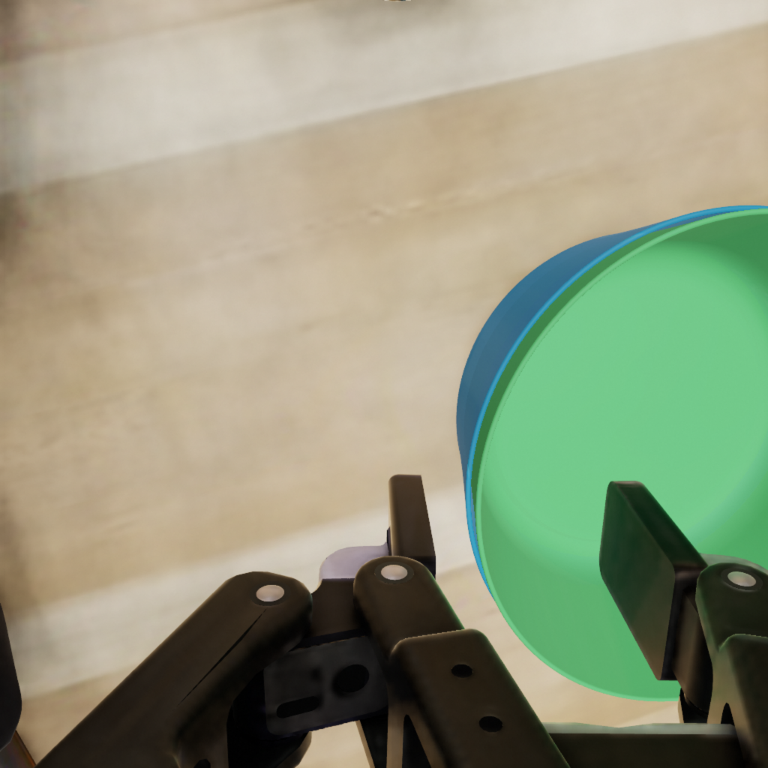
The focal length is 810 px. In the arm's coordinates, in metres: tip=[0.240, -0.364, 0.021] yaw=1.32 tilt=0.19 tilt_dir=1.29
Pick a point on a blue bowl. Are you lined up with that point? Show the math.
Blue bowl: pixel (484, 373)
Spot straight below the gripper: (478, 472)
Offset right in the image ~ 0.001 m
Offset up in the image ~ 0.024 m
Image right, in the arm's axes = (cos(yaw), sin(yaw)) = (cos(1.32), sin(1.32)) = (0.248, 0.969)
Image up, in the arm's axes = (-sin(yaw), cos(yaw)) = (-0.969, 0.248)
Move = offset right * image right + offset up * image up = 0.001 * (0.248, 0.969) + 0.024 * (-0.969, 0.248) = (-0.023, 0.007) m
Goal = tip + move = (0.240, -0.364) + (-0.023, 0.007) = (0.217, -0.357) m
Length of the move = sqrt((-0.023)**2 + 0.007**2) = 0.024 m
Lined up (within 0.02 m)? 0.024 >= 0.02, so no
